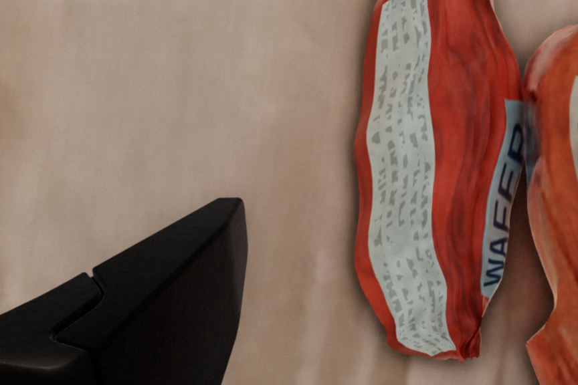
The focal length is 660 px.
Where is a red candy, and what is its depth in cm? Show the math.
Location: (426, 303)
Edges: (358, 182), (518, 182)
Apparent size = 518 - 358 = 160 px
Physical size: about 3.4 cm
Distance from the camera = focal length * physical size / apparent size = 660 * 3.4 / 160 = 14.0 cm
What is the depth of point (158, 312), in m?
0.07
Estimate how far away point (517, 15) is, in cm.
15.4
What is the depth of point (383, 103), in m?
0.14
